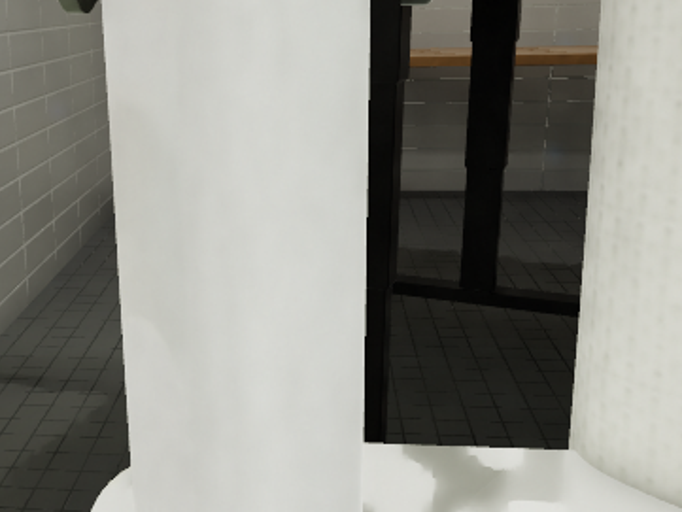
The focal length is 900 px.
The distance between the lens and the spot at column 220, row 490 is 0.22 metres.
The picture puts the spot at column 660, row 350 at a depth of 0.30 metres.
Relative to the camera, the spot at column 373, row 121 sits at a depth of 0.95 metres.
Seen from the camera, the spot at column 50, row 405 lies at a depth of 1.43 metres.
